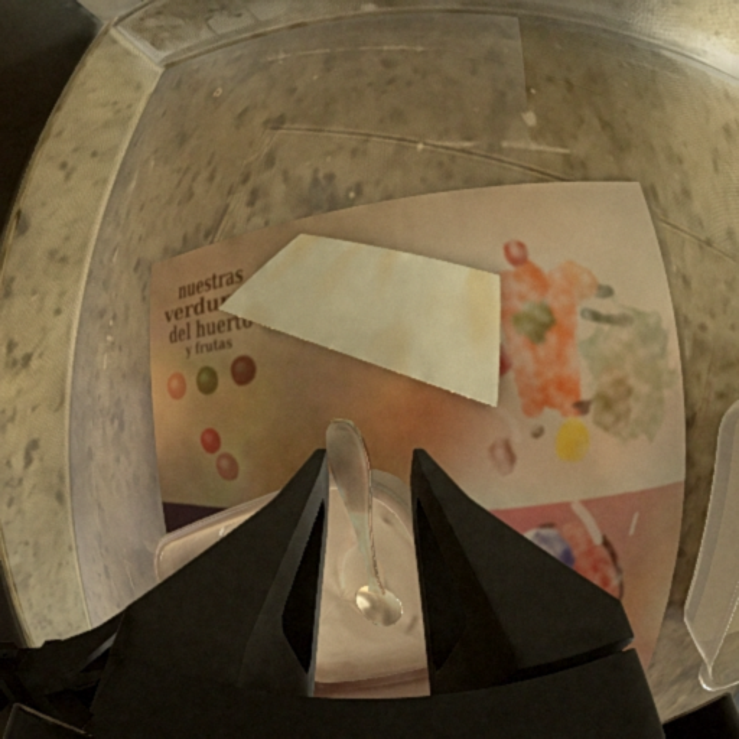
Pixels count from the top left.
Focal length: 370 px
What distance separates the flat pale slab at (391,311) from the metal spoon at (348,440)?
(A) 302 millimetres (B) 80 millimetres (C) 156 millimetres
(B)
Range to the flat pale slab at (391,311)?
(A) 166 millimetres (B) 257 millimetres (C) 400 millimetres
(A)
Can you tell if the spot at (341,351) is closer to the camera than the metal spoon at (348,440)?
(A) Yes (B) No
(B)
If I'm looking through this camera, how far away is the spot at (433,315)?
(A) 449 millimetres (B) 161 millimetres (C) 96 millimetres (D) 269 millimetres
(B)
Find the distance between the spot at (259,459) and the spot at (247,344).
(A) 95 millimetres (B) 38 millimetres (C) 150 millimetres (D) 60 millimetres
(D)
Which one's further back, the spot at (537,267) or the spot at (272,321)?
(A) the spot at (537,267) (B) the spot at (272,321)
(B)
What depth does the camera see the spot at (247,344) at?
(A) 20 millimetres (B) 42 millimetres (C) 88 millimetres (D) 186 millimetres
(D)
